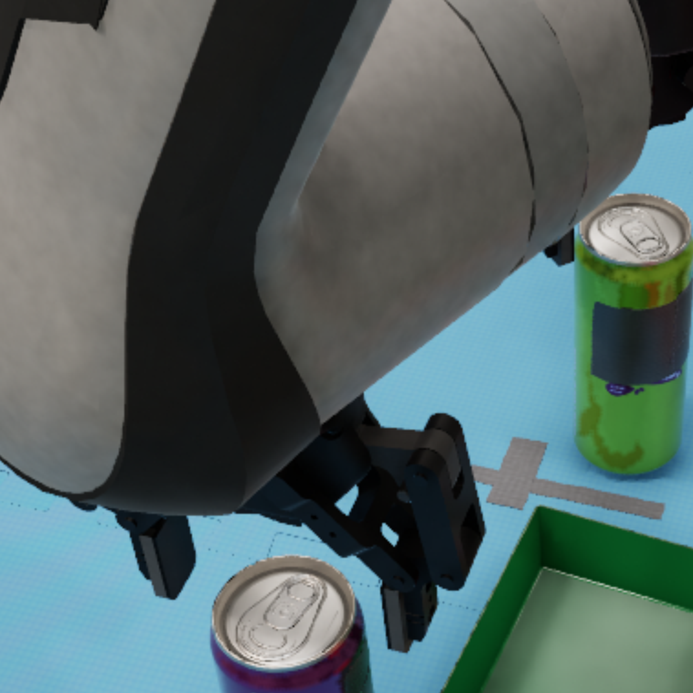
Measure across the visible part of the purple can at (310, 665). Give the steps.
Actual size ≈ 5.7 cm
Opposite edges: (217, 677), (369, 658)
Apparent size = √((369 - 217)² + (677 - 658)²) = 153 px
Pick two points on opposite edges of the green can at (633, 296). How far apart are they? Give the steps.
Actual size ≈ 14.8 cm
Opposite edges: (630, 475), (635, 193)
Apparent size = √((635 - 630)² + (475 - 193)²) = 282 px
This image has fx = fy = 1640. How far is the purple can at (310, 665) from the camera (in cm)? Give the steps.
Depth = focal length · actual size / apparent size = 1640 · 5.7 / 153 = 61.1 cm
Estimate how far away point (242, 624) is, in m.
0.609
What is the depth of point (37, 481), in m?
0.336
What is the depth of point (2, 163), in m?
0.288
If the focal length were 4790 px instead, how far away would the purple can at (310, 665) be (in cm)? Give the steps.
Depth = focal length · actual size / apparent size = 4790 · 5.7 / 153 = 178.5 cm
